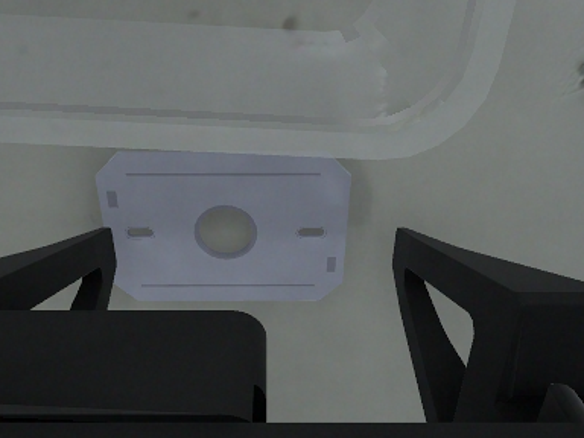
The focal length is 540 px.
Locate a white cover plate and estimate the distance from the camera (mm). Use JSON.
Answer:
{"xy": [283, 201], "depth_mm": 178}

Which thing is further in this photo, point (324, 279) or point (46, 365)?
point (324, 279)

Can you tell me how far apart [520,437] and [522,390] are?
3.5 cm

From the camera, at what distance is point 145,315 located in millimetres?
88

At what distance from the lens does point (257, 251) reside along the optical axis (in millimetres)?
188

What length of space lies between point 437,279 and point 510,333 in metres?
0.036

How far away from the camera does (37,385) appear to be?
7.8 centimetres

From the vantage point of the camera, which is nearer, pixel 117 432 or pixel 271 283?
pixel 117 432

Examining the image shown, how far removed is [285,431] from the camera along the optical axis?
0.232 ft

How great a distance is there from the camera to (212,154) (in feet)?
0.554

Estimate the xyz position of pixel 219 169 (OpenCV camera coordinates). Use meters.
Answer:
(-0.023, -0.016, 0.172)

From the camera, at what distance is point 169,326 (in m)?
0.087

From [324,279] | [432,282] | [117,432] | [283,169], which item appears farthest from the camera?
[324,279]

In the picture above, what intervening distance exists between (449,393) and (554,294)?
54 millimetres

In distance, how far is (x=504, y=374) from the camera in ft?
0.331

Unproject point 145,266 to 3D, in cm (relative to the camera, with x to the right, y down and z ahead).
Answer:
(-5.2, 1.7, 18.9)

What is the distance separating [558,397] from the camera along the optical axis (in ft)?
0.255
